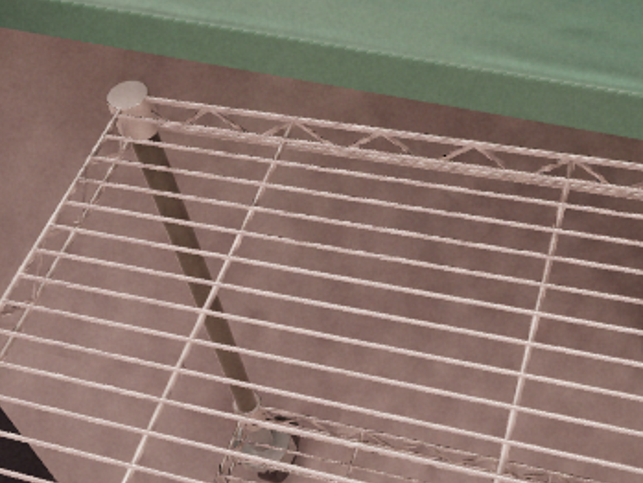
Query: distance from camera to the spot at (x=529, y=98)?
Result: 45.1 cm.
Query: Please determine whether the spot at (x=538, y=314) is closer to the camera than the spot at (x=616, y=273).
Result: Yes.
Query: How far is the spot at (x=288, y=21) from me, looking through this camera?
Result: 48.7 cm.
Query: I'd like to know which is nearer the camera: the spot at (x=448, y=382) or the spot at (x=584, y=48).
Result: The spot at (x=584, y=48).
